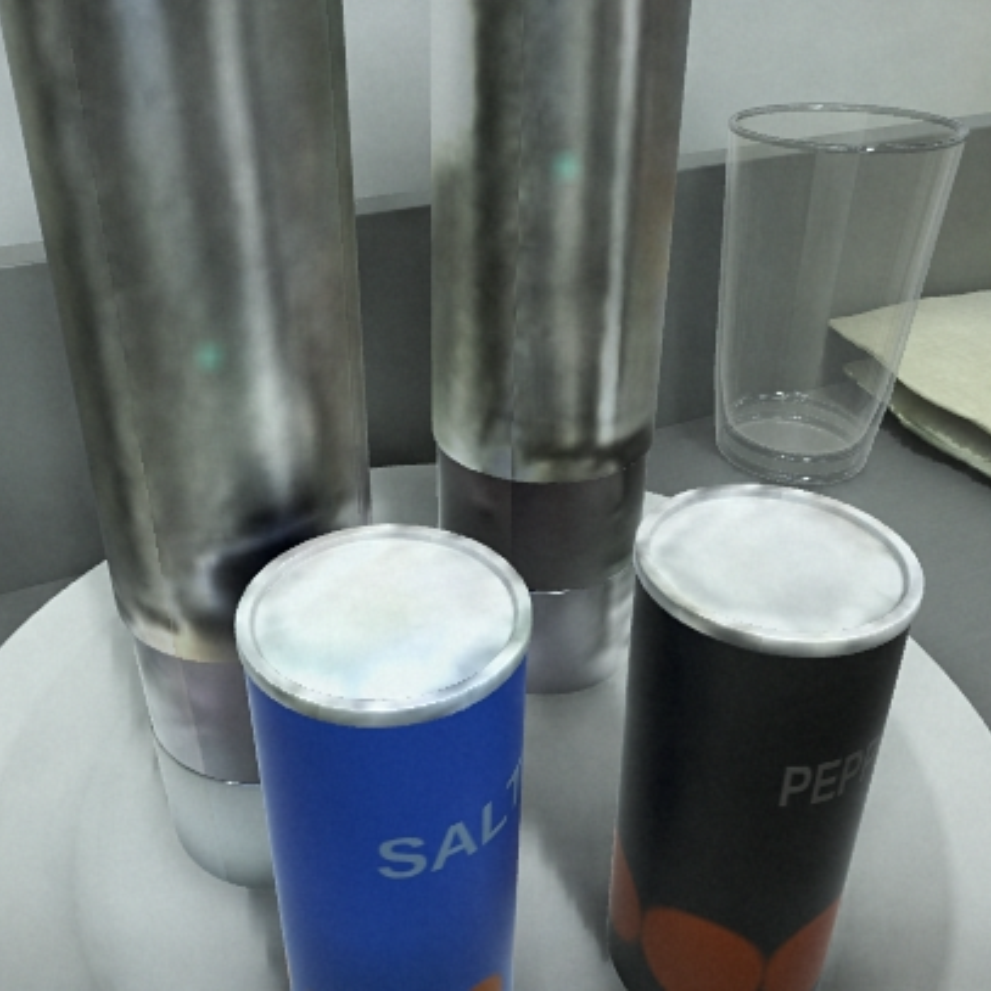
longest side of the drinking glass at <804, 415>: 12.7 centimeters
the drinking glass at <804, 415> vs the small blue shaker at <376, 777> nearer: the small blue shaker
